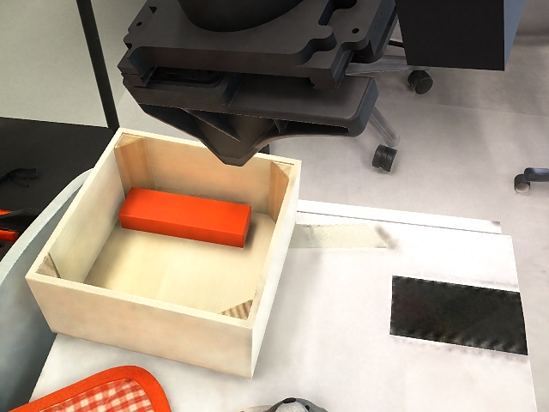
Pixel <186, 252> sits 16.2 inches from the camera.
The red block @ <231, 215> sits 16.3 inches from the camera.
The wooden box @ <205, 323> sits 12.4 inches from the camera.
The black cable @ <33, 172> sits 24.9 inches from the camera.
Pixel <224, 188> sits 16.8 inches from the camera.
Pixel <470, 100> sits 73.1 inches from the camera.
The image puts pixel <485, 342> at a depth of 14.8 inches.
Measured point to point, the black cable @ <33, 172> and the red block @ <231, 215> are 12.6 inches apart.
